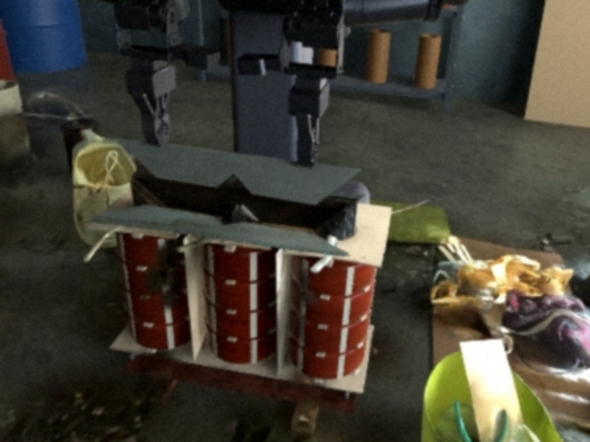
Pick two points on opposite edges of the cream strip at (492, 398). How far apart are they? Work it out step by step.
Actual span ≈ 10.4 cm
Opposite edges: (472, 403), (517, 394)
Span in pixels = √((517 − 472)² + (403 − 394)²) = 46 px
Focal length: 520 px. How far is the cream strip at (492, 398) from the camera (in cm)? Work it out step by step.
Depth = focal length × actual span ÷ span in pixels = 520 × 10.4 ÷ 46 = 117.6 cm
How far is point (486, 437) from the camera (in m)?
1.075
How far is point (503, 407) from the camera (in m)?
1.115
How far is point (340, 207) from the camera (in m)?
1.019
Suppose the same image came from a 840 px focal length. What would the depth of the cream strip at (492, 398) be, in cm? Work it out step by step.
Depth = focal length × actual span ÷ span in pixels = 840 × 10.4 ÷ 46 = 189.9 cm
